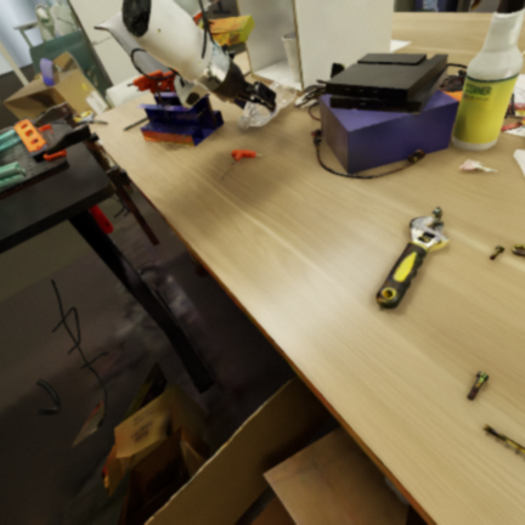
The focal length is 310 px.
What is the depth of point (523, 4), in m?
0.413
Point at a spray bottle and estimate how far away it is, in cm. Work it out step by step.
Location: (496, 66)
Edge pixels: (466, 69), (514, 86)
Size in pixels = √((514 − 466)² + (86 − 69)²) = 51 px
True size ≈ 7.2 cm
Depth = focal length × true size ÷ size in pixels = 310 × 7.2 ÷ 51 = 43.8 cm
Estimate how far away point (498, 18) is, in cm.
42.8
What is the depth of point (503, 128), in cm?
56.2
